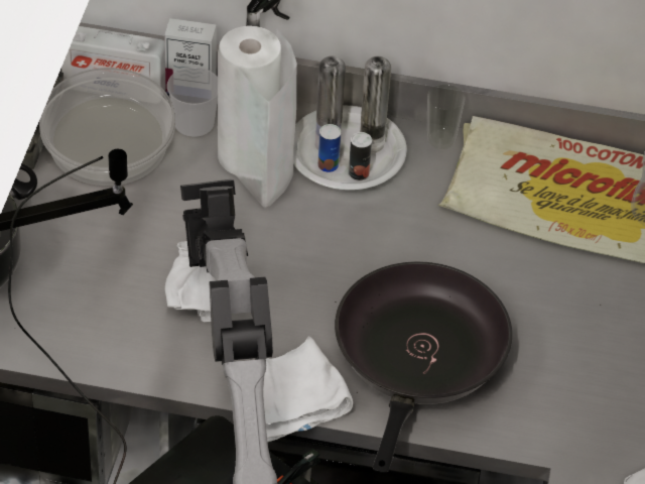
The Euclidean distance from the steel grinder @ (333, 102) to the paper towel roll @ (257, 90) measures 0.2 m.
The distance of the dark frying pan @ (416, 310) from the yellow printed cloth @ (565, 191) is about 0.4 m.
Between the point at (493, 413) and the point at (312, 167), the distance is 0.7 m.
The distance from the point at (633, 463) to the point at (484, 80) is 0.9 m.
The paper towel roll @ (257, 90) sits 3.8 m from the camera.
